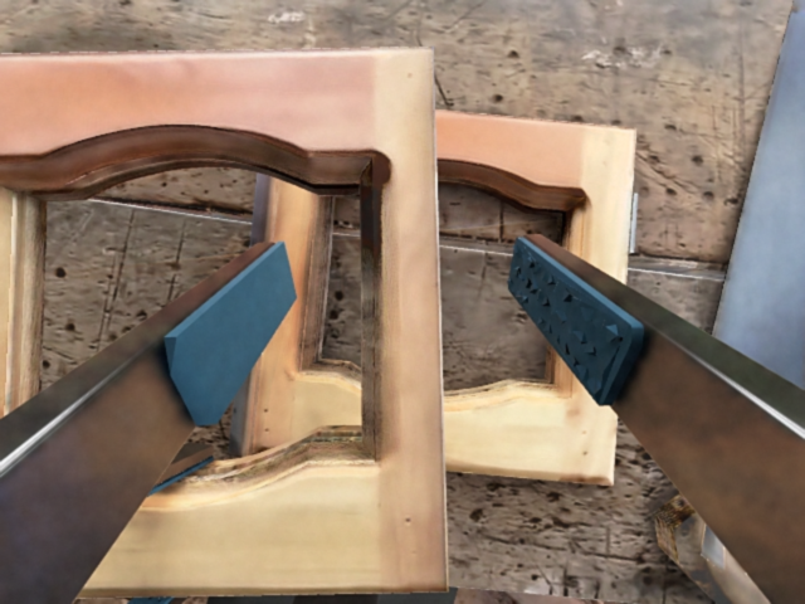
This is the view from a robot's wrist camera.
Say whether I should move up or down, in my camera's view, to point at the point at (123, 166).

Up

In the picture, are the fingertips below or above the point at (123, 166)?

Below

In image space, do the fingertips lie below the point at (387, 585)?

No

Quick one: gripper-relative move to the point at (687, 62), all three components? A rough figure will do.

27 cm to the right, 10 cm up, 24 cm forward

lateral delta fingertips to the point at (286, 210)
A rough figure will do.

9 cm to the left

